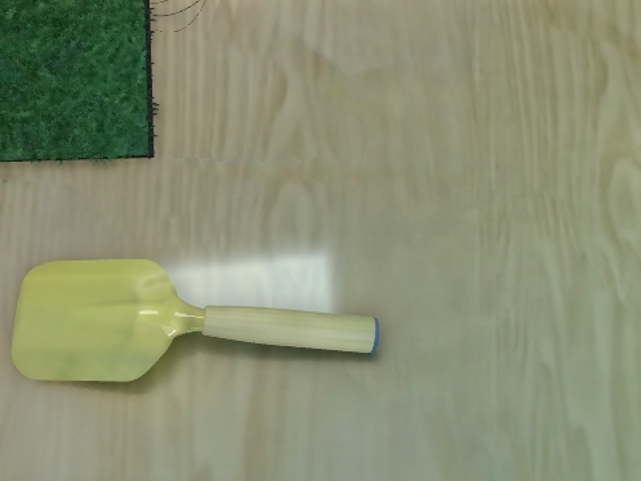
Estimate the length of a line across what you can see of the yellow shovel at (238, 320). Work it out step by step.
Actual span ≈ 19.5 cm
Opposite edges: (14, 320), (377, 320)
Span in pixels = 377 − 14 = 363 px
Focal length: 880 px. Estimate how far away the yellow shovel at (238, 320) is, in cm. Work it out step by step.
Distance = focal length × actual span ÷ span in pixels = 880 × 19.5 ÷ 363 = 47.3 cm
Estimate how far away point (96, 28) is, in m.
0.539
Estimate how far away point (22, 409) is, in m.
0.470
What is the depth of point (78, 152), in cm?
51.4
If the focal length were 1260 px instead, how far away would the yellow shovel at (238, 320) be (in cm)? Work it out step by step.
Distance = focal length × actual span ÷ span in pixels = 1260 × 19.5 ÷ 363 = 67.7 cm
